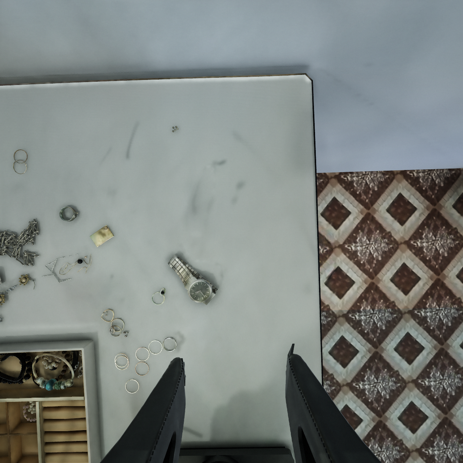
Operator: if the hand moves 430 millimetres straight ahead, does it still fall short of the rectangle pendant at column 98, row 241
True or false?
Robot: False.
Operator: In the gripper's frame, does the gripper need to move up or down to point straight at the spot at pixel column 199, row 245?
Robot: Down.
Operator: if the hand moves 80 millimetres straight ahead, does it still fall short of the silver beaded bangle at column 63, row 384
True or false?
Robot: True.
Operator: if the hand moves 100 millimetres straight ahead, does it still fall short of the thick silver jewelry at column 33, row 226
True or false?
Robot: True.
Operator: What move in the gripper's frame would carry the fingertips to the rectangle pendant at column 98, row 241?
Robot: Left: 192 millimetres / down: 92 millimetres / forward: 262 millimetres.
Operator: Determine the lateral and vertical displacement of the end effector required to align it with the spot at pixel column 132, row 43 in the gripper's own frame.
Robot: Left: 124 millimetres / up: 148 millimetres.
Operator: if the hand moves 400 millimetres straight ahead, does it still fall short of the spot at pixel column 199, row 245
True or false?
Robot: False.
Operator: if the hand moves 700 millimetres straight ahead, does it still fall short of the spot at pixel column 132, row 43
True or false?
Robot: False.
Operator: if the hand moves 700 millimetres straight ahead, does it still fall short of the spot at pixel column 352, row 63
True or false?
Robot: False.
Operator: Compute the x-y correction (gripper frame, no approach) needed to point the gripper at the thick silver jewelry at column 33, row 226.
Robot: Left: 283 millimetres / down: 73 millimetres.
